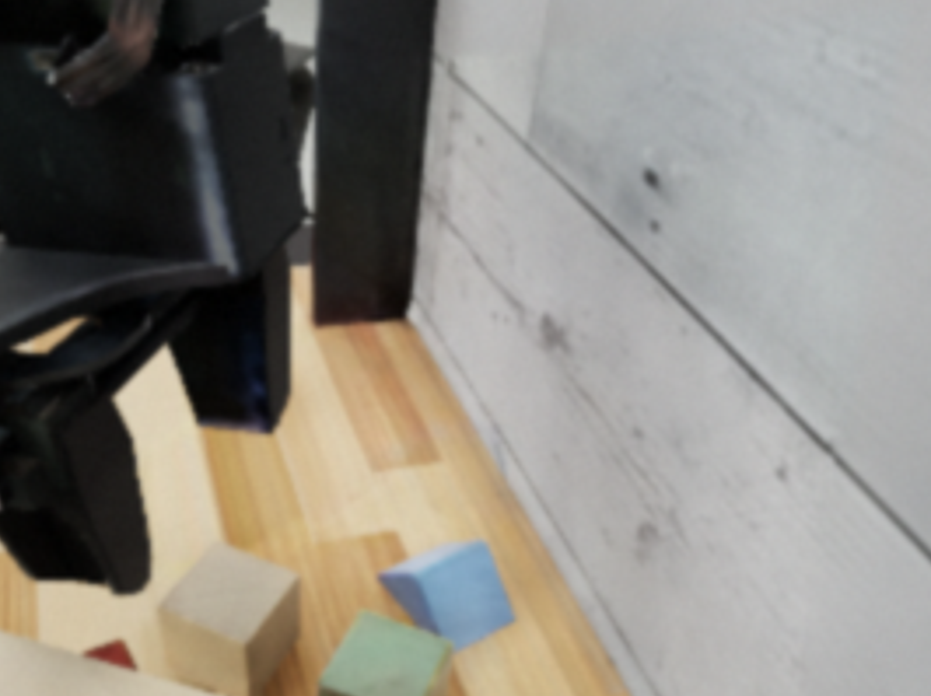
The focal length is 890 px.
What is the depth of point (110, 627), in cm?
27.9
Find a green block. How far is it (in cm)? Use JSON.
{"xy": [383, 659], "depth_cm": 24.4}
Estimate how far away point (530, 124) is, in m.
0.285
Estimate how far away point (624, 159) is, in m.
0.238
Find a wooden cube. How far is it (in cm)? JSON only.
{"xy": [218, 648], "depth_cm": 25.0}
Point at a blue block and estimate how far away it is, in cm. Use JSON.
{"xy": [428, 582], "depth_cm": 28.2}
